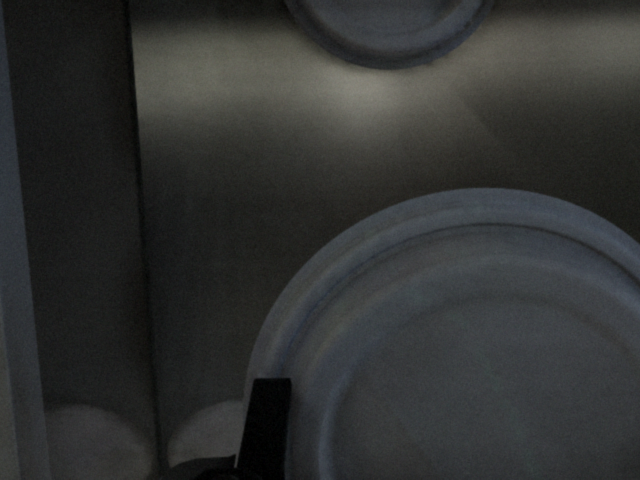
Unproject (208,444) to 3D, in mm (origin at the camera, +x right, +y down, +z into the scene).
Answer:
(-47, 87, 363)

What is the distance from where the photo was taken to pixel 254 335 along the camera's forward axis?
356 millimetres

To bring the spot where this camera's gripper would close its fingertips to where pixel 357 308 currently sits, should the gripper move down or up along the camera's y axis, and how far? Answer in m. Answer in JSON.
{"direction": "up", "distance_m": 0.020}

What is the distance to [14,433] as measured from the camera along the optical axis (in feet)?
0.594

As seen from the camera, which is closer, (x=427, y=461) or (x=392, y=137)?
(x=427, y=461)

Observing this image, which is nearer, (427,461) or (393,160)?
(427,461)

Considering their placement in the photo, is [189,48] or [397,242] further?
[189,48]

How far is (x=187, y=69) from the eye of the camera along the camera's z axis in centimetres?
33.0

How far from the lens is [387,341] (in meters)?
0.151

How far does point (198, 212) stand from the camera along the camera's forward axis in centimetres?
34.3

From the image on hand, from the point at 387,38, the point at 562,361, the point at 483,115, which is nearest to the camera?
the point at 562,361

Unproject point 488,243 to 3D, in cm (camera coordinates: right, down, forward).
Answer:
(3.0, 0.1, 15.2)

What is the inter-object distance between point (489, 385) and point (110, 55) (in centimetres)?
19.8

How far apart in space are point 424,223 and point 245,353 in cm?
21.4

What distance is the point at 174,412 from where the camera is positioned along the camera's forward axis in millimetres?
363

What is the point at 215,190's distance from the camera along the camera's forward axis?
0.341 meters

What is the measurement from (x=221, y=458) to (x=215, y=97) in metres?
0.220

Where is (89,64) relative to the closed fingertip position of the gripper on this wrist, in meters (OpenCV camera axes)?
(-0.103, -0.087, 0.096)

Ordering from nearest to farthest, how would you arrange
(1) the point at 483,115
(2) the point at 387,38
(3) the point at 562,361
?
(3) the point at 562,361 < (2) the point at 387,38 < (1) the point at 483,115

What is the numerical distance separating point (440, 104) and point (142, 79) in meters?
0.117

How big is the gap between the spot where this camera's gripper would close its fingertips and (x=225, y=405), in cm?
20.6

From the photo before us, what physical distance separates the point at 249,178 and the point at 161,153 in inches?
1.42

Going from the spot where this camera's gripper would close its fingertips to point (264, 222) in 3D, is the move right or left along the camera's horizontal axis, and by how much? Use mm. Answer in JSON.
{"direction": "left", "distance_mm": 54}

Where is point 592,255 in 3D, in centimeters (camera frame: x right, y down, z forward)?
(5.1, 0.3, 15.8)

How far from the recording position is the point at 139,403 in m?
0.327

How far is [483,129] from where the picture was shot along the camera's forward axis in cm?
34.0

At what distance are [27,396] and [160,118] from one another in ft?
0.547
